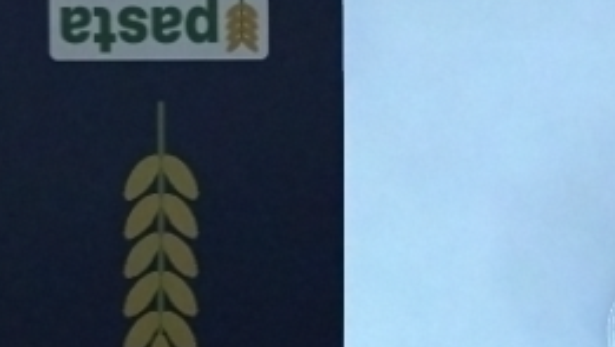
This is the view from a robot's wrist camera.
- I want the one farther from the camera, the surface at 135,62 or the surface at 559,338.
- The surface at 559,338
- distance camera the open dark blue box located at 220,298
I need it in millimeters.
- 112 mm
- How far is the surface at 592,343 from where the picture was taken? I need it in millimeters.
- 381 mm
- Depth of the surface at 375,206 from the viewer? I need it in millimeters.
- 334 mm
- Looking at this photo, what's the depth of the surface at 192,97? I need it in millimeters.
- 112 mm
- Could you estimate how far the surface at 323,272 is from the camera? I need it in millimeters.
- 115 mm
